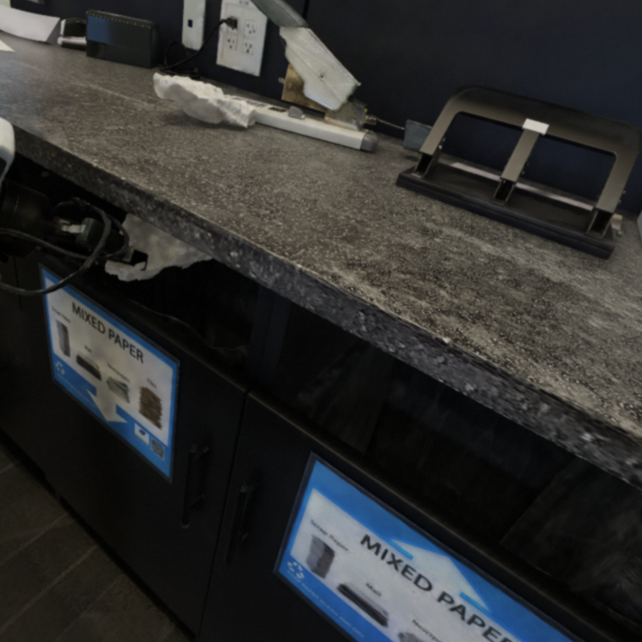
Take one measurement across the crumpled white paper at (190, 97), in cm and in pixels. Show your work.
True size ≈ 16.7 cm
Opposite edges: (154, 85), (254, 118)
Apparent size = √((254 - 154)² + (118 - 85)²) = 105 px
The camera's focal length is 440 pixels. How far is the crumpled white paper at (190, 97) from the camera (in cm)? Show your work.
Distance = focal length × true size / apparent size = 440 × 16.7 / 105 = 70.0 cm
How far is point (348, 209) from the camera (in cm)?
49.4
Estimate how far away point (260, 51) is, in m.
1.010
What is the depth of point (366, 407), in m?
0.761
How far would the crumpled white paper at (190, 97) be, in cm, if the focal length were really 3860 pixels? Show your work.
Distance = focal length × true size / apparent size = 3860 × 16.7 / 105 = 613.9 cm
